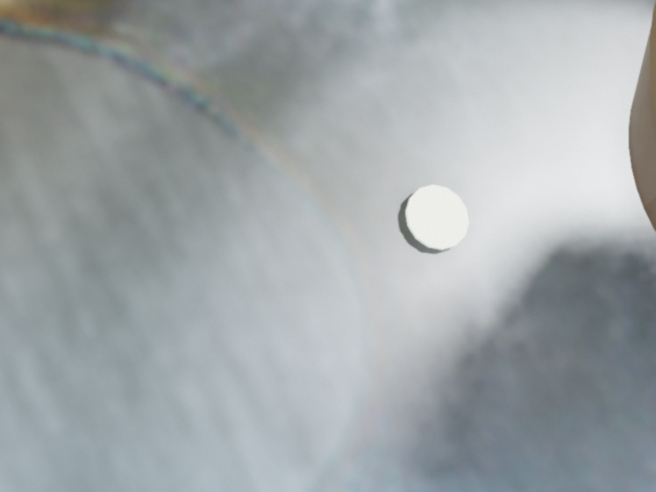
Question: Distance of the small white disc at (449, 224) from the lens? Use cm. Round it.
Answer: 25

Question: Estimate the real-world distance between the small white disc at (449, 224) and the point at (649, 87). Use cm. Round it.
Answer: 6

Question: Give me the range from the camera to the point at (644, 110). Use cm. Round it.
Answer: 25

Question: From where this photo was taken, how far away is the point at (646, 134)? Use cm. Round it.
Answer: 25

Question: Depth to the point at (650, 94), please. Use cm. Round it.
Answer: 24

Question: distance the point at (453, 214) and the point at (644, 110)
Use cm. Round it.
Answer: 5

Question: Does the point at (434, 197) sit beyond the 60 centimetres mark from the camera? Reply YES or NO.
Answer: NO

